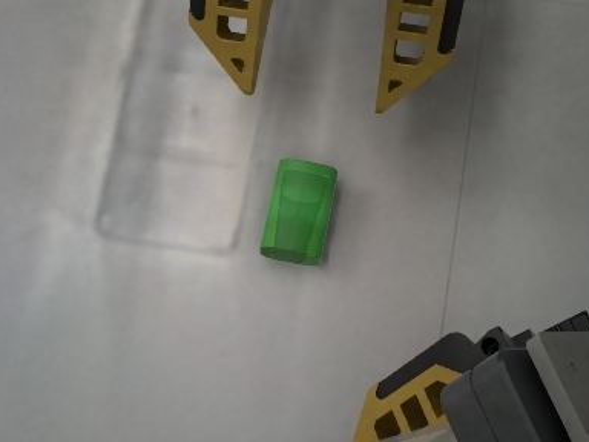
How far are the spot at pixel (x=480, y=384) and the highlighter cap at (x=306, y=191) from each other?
7.6 inches

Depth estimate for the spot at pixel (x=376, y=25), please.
24.7 inches

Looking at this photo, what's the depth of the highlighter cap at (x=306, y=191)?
22.8 inches

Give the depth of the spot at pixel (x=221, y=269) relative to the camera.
22.9 inches

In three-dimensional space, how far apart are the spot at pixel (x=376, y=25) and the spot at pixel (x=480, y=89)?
2.0 inches

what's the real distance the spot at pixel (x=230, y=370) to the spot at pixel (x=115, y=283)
2.2 inches

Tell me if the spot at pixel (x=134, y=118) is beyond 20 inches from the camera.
yes

